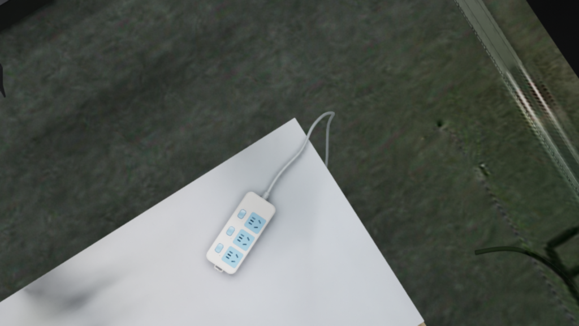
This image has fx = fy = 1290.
(1) What depth does the camera see the spot at (20, 301) at? (Unit: cm) Use a full sentence.
Solution: The range from the camera to the spot at (20, 301) is 265 centimeters.
(2) What depth does the camera see the white power strip @ (250, 216) at? (Unit: cm) Use a full sentence.
Solution: The range from the camera to the white power strip @ (250, 216) is 265 centimeters.
(3) What depth does the camera see the spot at (528, 19) at? (Unit: cm) Use a full sentence.
Solution: The range from the camera to the spot at (528, 19) is 348 centimeters.
(4) What depth does the camera see the spot at (251, 80) at? (Unit: cm) Use a full sentence.
Solution: The range from the camera to the spot at (251, 80) is 343 centimeters.
(5) What depth does the camera see the spot at (155, 288) at? (Unit: cm) Use a full sentence.
Solution: The range from the camera to the spot at (155, 288) is 266 centimeters.
